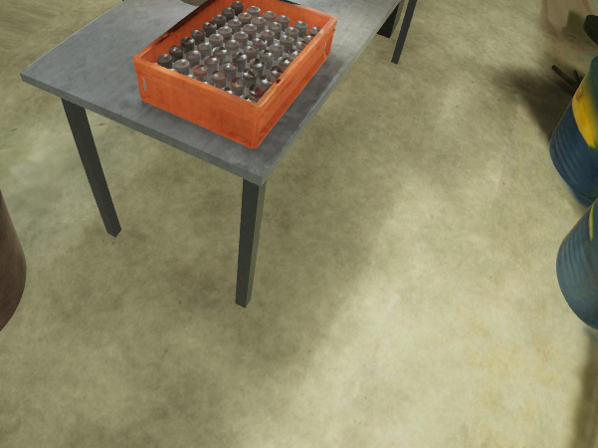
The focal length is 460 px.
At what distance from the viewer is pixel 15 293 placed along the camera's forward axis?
4.526 ft

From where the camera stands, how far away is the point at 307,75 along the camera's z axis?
1.057 metres

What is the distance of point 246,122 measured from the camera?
2.897ft

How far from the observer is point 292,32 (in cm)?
102.9

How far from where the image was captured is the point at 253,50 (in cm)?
97.0

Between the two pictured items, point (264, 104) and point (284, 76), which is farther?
point (284, 76)

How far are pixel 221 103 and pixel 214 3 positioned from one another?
35.6 centimetres

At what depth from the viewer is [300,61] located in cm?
92.0

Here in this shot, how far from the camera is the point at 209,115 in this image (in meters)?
0.917

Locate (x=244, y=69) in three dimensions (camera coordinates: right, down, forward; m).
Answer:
(-0.115, -0.340, 0.970)

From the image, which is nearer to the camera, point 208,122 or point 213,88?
point 213,88

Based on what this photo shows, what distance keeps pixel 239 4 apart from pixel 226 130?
40.0 cm

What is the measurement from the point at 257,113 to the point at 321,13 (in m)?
0.396

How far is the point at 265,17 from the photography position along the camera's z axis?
1059mm

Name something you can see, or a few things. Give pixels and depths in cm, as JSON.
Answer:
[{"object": "orange crate", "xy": [223, 107], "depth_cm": 85.8}]

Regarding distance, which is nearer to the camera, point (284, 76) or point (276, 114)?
point (284, 76)

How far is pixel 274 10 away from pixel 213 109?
14.96 inches

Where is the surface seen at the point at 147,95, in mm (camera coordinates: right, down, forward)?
(-331, -286, 954)
